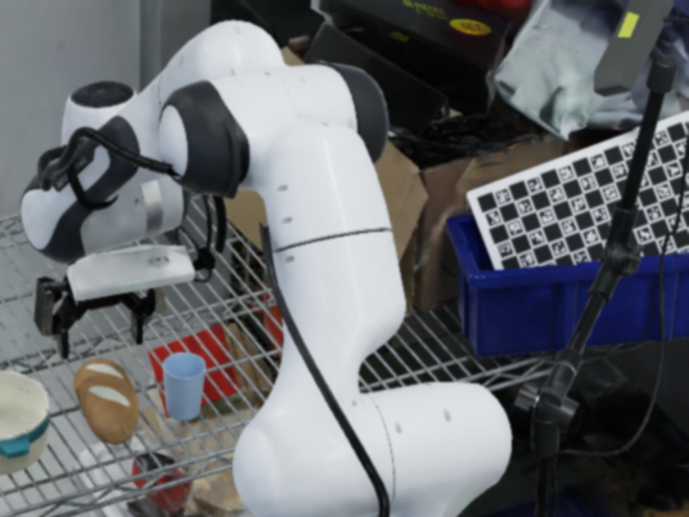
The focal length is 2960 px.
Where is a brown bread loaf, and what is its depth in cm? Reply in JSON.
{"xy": [112, 398], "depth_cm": 332.9}
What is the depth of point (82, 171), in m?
2.981
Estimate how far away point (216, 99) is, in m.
2.702
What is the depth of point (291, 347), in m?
2.644
